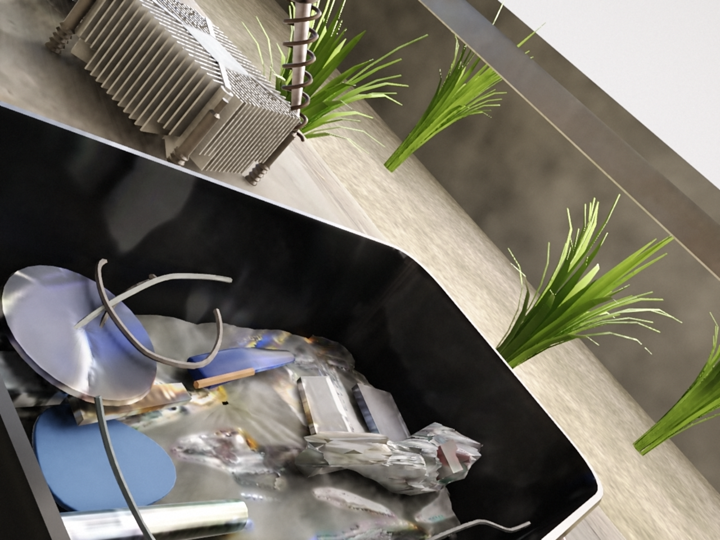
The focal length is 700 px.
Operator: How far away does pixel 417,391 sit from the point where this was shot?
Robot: About 9.9 inches
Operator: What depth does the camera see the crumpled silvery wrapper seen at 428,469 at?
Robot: About 8.0 inches
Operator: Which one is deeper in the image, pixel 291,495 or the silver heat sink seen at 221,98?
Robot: The silver heat sink seen at 221,98
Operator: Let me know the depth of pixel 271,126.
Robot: About 12.5 inches
